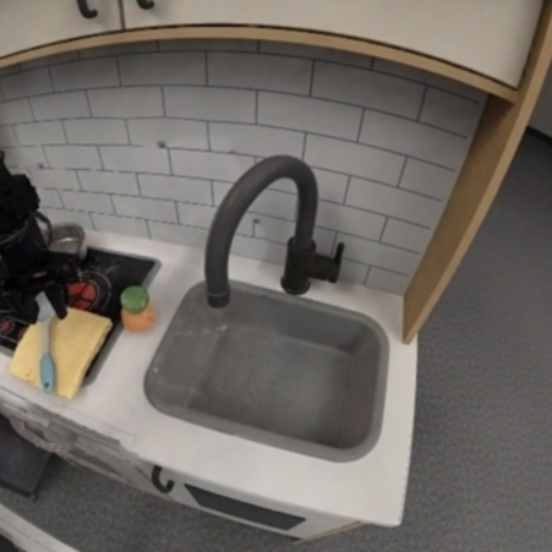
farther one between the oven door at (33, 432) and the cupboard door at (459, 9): the oven door
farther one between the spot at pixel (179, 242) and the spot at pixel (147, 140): the spot at pixel (179, 242)
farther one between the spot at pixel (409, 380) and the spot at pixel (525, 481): the spot at pixel (525, 481)
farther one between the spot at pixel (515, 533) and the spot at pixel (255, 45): the spot at pixel (515, 533)
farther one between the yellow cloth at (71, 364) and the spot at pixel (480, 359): the spot at pixel (480, 359)
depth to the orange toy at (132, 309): 348 millimeters
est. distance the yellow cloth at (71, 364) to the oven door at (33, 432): 348 millimeters
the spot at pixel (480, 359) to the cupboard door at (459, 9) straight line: 1264 millimeters
